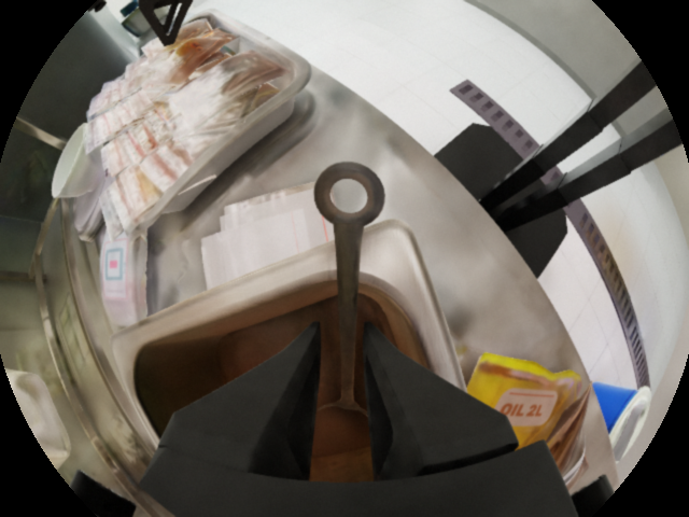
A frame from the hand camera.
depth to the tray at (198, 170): 0.157m
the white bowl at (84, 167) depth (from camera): 0.168m
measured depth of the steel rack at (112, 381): 0.154m
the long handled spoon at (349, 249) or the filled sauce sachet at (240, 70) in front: the long handled spoon
